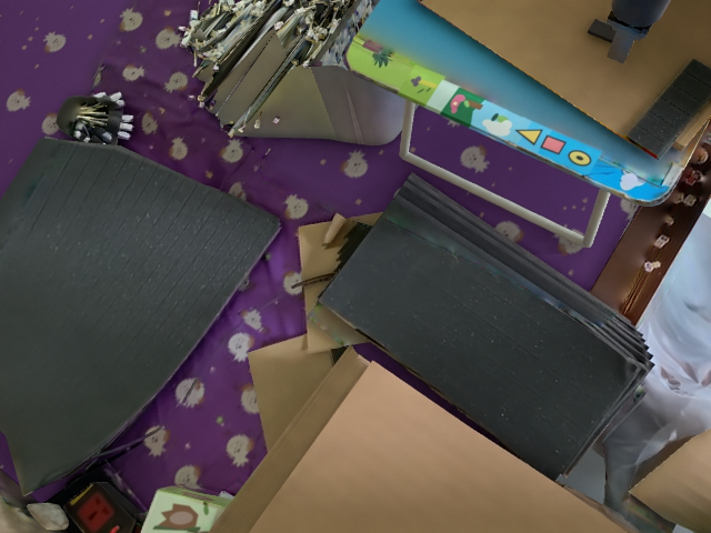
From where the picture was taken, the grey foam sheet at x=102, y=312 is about 102.0 centimeters away.
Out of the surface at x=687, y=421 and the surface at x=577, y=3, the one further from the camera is the surface at x=687, y=421.
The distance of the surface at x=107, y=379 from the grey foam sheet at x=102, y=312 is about 10.8 centimeters.
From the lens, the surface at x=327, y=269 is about 101.7 centimeters away.
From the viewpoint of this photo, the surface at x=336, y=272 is 101.3 centimeters away.
